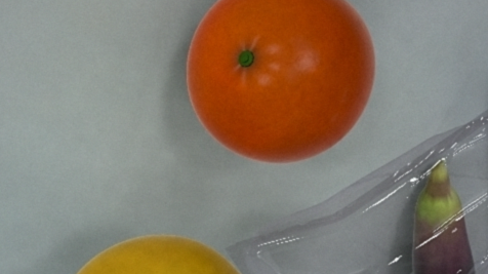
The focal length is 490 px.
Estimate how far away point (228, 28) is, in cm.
17.6
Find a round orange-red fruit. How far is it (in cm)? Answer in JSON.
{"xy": [306, 78], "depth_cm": 16.7}
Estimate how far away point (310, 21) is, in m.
0.167
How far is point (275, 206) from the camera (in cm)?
32.2
